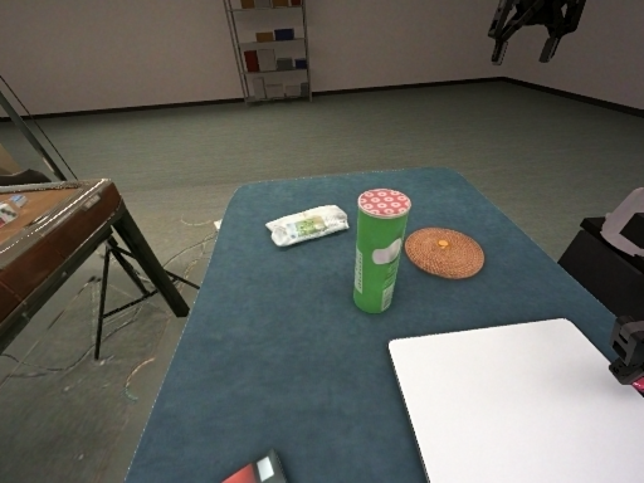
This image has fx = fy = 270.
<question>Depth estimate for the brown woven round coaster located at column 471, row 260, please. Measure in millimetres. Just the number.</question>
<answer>534</answer>
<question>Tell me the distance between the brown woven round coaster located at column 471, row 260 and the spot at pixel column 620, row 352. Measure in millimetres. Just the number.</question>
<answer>270</answer>
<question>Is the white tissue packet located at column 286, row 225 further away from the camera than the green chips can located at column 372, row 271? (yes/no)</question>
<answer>yes</answer>
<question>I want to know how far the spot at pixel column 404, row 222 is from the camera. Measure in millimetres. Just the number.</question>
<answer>349</answer>
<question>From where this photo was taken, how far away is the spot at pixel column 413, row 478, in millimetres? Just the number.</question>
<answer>293</answer>
